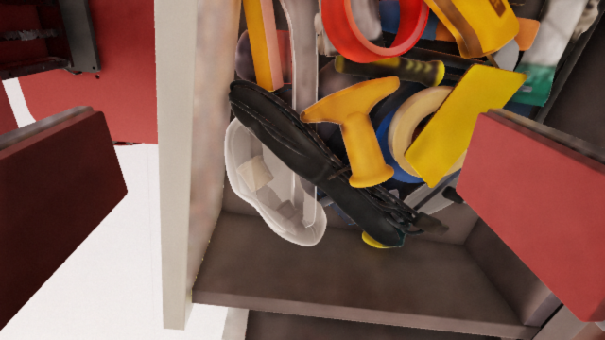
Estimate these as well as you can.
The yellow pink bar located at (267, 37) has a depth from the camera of 21.1 centimetres.
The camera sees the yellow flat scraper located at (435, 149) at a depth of 22.4 centimetres.
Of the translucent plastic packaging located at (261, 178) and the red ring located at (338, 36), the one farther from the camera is the translucent plastic packaging.
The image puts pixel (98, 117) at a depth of 6.7 centimetres.
